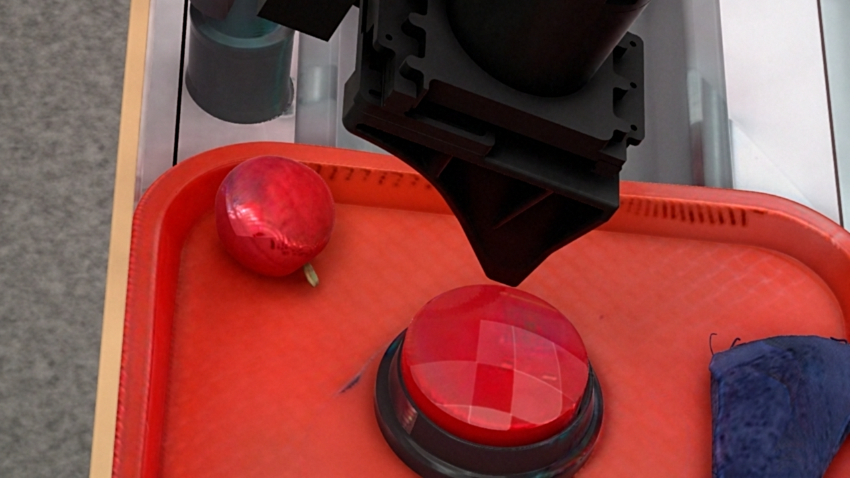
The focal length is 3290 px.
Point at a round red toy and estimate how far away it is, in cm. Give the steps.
Position in the image: (284, 205)
Edges: (215, 199), (332, 232)
Apparent size = sqrt((332 - 215)^2 + (232 - 199)^2) = 122 px
Real size: about 4.7 cm
Depth = focal length * real size / apparent size = 3290 * 4.7 / 122 = 126.7 cm
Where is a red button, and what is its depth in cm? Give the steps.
Position in the image: (483, 364)
Edges: (375, 381), (598, 381)
Apparent size = 598 - 375 = 223 px
Real size: about 8.5 cm
Depth = focal length * real size / apparent size = 3290 * 8.5 / 223 = 125.4 cm
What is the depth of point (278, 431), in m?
1.240
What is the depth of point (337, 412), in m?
1.249
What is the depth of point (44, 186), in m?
2.302
